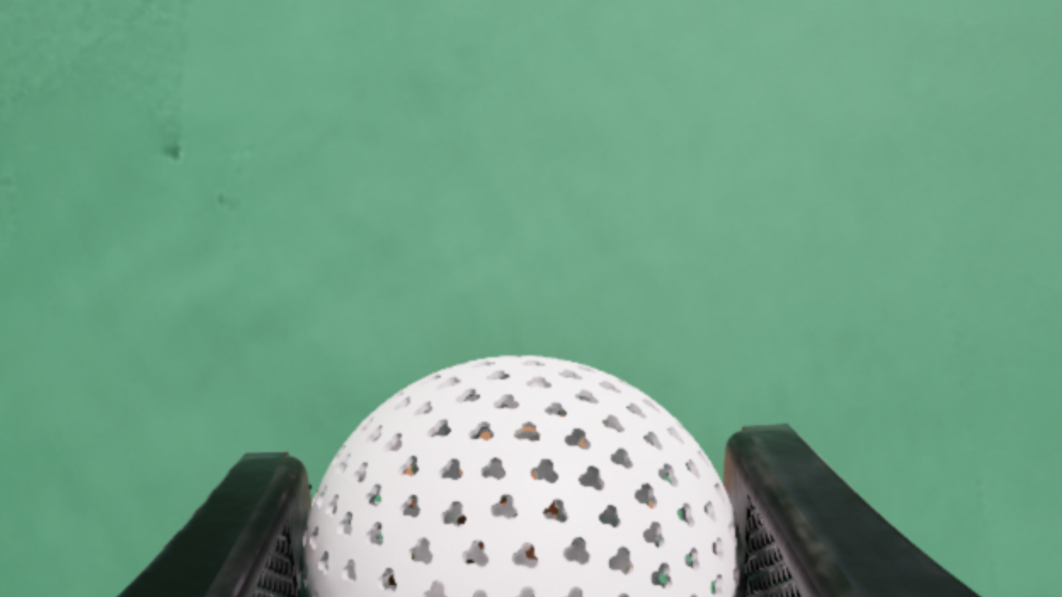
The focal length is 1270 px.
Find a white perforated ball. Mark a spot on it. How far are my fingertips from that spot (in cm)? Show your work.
Where the fingertips would meet: pixel (517, 518), depth ≈ 12.4 cm
White perforated ball: pixel (341, 545), depth ≈ 10.4 cm
Forward = object depth - fingertip depth = 10.4 - 12.4 = -2.0 cm
Right of the fingertips ≈ -1.6 cm
Down from the fingertips ≈ 0.0 cm
Distance = √(forward² + right² + down²) = √((-2.0)² + (-1.6)² + 0.0²) = 2.6 cm
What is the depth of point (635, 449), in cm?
10.3
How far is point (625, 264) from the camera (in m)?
0.196
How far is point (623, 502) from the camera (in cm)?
10.0
